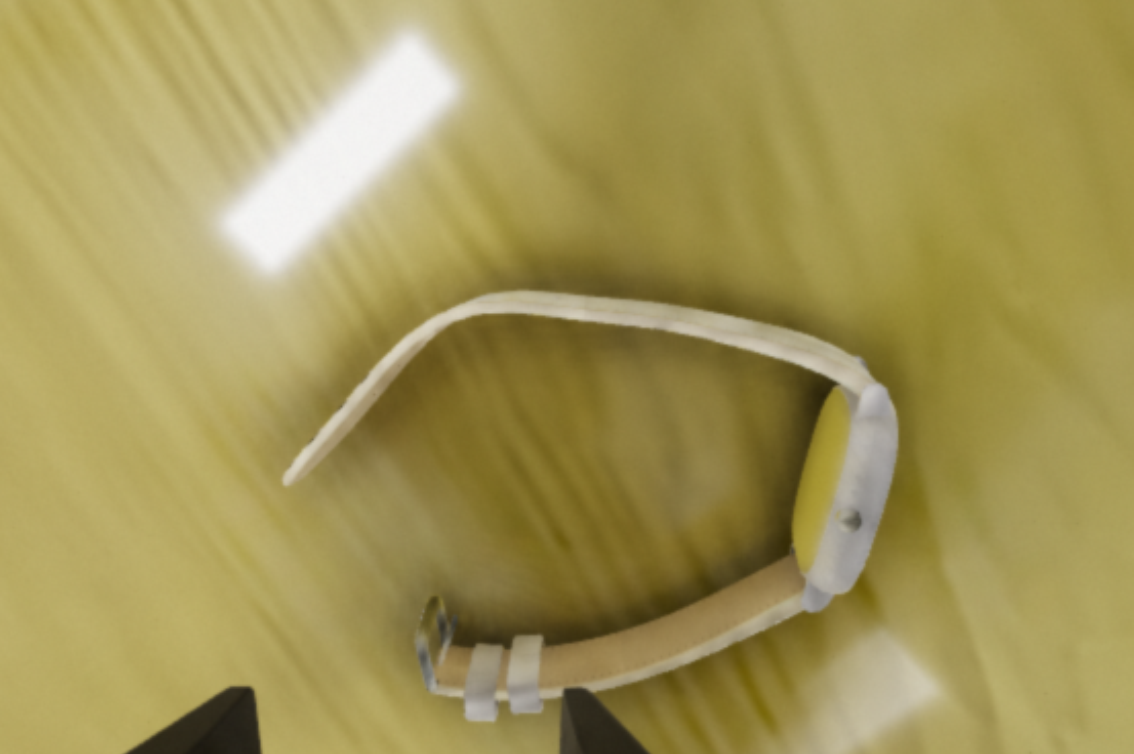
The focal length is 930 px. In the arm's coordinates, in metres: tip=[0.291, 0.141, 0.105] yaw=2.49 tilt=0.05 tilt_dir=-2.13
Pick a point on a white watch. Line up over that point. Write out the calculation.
White watch: pixel (854, 498)
Where the gripper would land: (440, 505)
Gap right in the image ≈ 0.063 m
Gap up in the image ≈ 0.014 m
Image right, in the arm's axes = (cos(yaw), sin(yaw)) = (cos(2.49), sin(2.49)) = (-0.795, 0.606)
Image up, in the arm's axes = (-sin(yaw), cos(yaw)) = (-0.606, -0.795)
Move = gap right × image right + gap up × image up = 0.063 × (-0.795, 0.606) + 0.014 × (-0.606, -0.795) = (-0.059, 0.027) m
New position = tip + move = (0.291, 0.141) + (-0.059, 0.027) = (0.232, 0.168) m
Distance to move = √((-0.059)² + 0.027²) = 0.065 m
Lined up to begin with (within 0.02 m)? 0.065 ≥ 0.02, so no
